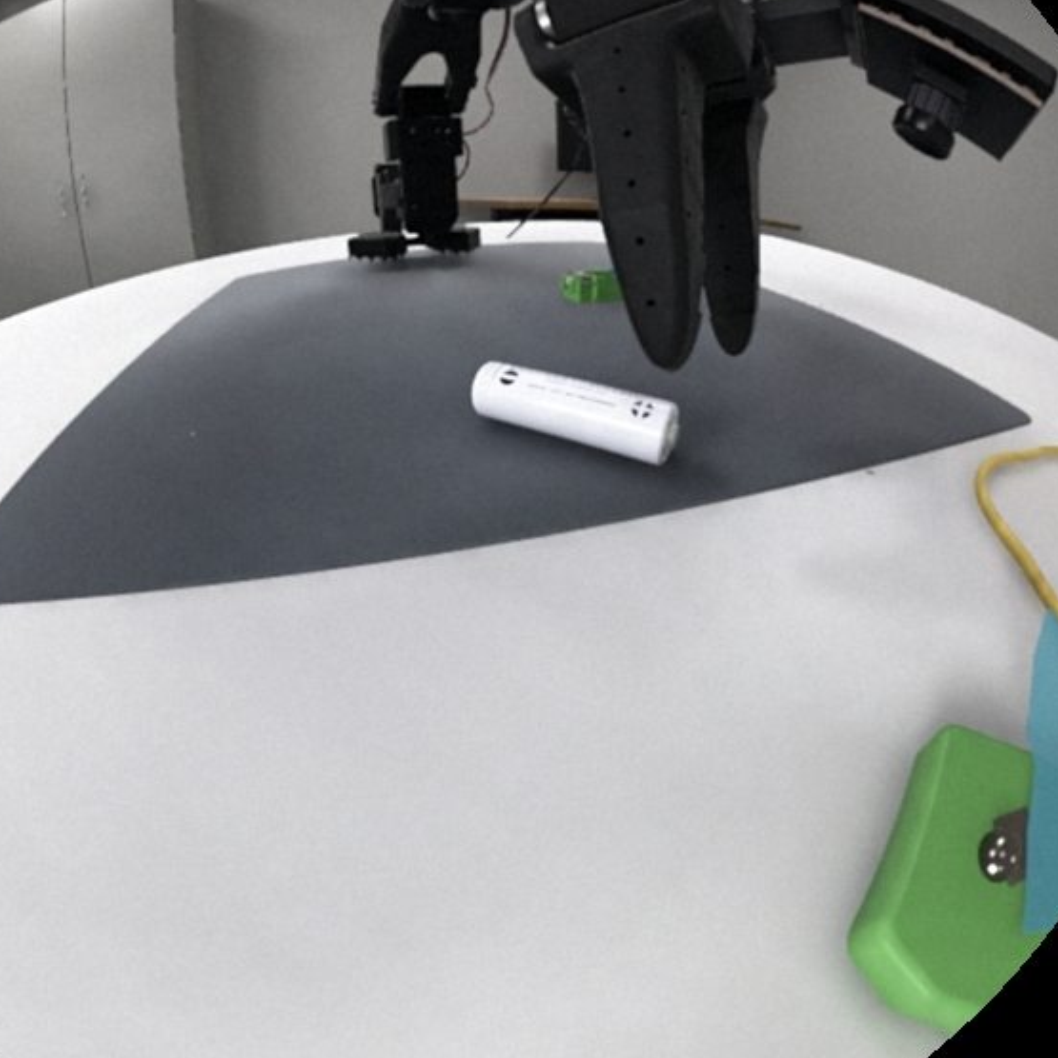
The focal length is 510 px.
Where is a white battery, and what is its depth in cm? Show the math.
Pixel: (631, 416)
Edges: (569, 438), (583, 381)
Span in the image = √((583 − 569)² + (438 − 381)²) = 59 px
Physical span ≈ 1.3 cm
Depth = focal length × physical span ÷ span in the image = 510 × 1.3 ÷ 59 = 11.2 cm
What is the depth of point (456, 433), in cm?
12.8
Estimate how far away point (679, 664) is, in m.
0.067
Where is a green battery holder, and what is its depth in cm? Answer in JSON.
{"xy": [607, 290], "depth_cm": 24.8}
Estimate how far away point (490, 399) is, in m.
0.124
